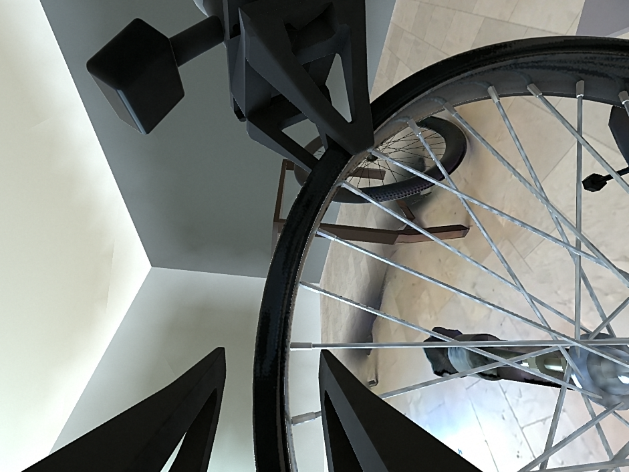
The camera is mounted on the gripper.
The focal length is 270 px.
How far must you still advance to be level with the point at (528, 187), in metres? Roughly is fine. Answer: 0.07 m
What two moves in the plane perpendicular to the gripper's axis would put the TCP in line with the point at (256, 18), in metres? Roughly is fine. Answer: 0.01 m to the left / 0.14 m up
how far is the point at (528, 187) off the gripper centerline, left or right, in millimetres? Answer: 144 mm to the right
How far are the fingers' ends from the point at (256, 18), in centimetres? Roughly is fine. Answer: 16 cm
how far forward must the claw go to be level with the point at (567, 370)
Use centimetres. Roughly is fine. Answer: 4 cm
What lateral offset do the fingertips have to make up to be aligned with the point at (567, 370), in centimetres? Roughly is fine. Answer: 18 cm to the right
